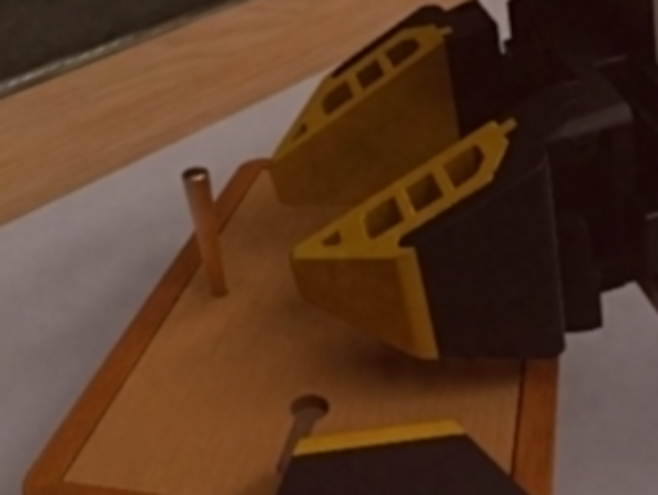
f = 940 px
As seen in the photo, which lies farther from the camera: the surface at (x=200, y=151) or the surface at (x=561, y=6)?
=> the surface at (x=200, y=151)
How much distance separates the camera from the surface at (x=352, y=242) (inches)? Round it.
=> 9in
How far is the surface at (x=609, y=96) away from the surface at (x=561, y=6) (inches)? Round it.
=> 2in
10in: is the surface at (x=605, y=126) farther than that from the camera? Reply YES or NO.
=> NO
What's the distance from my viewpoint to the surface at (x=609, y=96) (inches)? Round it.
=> 8in
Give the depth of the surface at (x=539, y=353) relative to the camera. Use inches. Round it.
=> 9in
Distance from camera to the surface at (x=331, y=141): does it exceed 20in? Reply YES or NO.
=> NO
